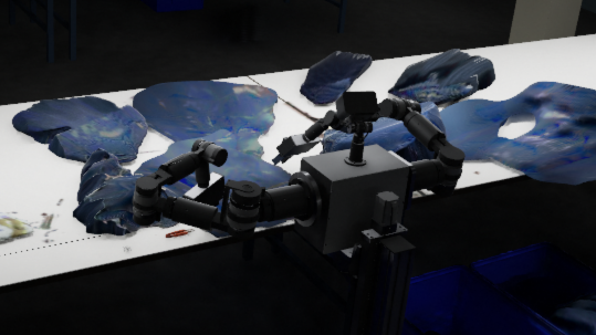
Question: Distance between the denim garment at (221, 111) and point (358, 303) please
Give it in m.
Answer: 1.36m

Question: Quick one: depth of point (96, 119) (m)?
Answer: 3.90m

Question: Checking: how far is point (96, 119) from point (159, 94) (m)?
Answer: 0.40m

Question: Looking at this photo, what's the depth of the denim garment at (221, 111) (m)?
Answer: 4.13m

Question: Which is nearer to us in this shot, point (358, 303) or point (533, 281)?
Answer: Point (358, 303)

Question: Say which is nearer to the lens: point (500, 117) or point (239, 218).
Answer: Point (239, 218)

Question: For this image, determine the depth of point (239, 80). Give it in m.
Answer: 4.61m

Question: From the camera, how far is point (159, 94) (m)?
Answer: 4.22m

